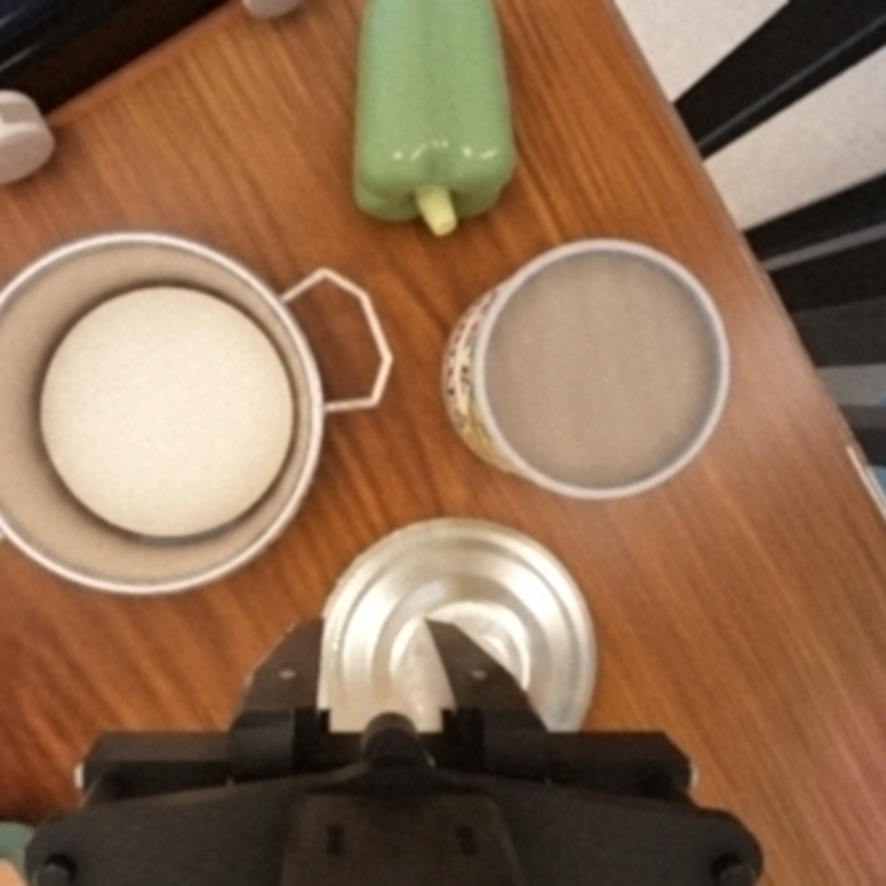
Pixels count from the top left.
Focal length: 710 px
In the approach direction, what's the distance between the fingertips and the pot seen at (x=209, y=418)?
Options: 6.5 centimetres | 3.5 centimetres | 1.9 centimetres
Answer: 6.5 centimetres
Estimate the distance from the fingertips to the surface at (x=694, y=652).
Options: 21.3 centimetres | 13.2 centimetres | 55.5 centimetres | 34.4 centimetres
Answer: 13.2 centimetres
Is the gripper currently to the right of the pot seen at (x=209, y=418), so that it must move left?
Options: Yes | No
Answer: Yes
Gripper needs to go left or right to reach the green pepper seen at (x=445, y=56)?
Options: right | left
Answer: right
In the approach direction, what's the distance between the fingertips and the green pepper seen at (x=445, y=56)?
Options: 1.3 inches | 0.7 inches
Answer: 1.3 inches
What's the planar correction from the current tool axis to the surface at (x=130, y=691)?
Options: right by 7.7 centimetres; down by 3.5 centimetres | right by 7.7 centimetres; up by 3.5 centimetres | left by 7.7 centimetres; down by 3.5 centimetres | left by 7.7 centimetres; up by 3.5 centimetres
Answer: left by 7.7 centimetres; down by 3.5 centimetres
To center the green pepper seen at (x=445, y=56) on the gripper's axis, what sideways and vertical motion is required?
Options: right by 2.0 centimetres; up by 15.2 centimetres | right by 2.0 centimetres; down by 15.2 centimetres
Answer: right by 2.0 centimetres; up by 15.2 centimetres
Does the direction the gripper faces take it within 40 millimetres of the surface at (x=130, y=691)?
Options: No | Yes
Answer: No
